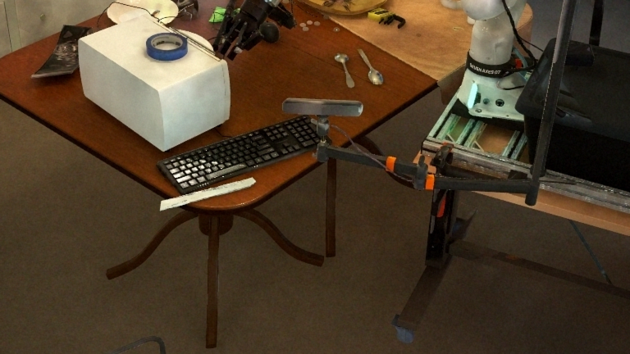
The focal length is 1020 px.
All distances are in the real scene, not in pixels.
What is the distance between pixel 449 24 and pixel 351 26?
0.321m

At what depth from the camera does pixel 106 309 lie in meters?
3.281

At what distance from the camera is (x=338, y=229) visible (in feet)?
11.972

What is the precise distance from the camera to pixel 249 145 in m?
2.650

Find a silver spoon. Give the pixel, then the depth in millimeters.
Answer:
(375, 78), 2960 millimeters

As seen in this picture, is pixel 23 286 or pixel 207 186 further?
pixel 23 286

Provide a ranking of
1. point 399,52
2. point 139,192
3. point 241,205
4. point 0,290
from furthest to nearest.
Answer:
point 139,192
point 0,290
point 399,52
point 241,205

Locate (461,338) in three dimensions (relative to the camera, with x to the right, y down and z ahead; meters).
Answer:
(0.468, 0.515, 3.244)

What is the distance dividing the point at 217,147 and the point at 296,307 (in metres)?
0.875

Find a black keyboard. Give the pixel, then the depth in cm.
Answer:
(282,139), 268.7 cm

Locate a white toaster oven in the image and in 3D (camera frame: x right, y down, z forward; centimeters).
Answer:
[117, 76], at (-51.0, -26.0, 262.6)

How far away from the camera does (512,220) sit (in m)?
3.735

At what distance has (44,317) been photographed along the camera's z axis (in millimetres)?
3241

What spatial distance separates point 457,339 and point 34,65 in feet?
5.086

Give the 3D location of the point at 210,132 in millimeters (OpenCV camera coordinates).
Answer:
(-281, -120, 2727)

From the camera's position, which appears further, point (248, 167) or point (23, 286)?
point (23, 286)

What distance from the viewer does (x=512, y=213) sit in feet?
12.356

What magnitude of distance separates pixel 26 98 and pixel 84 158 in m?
1.122

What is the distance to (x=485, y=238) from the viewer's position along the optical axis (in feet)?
11.963

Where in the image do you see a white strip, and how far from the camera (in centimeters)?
[203, 194], 250.2 centimeters

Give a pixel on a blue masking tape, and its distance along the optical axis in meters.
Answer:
(149, 48), 2.620 meters

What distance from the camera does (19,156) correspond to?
12.876ft
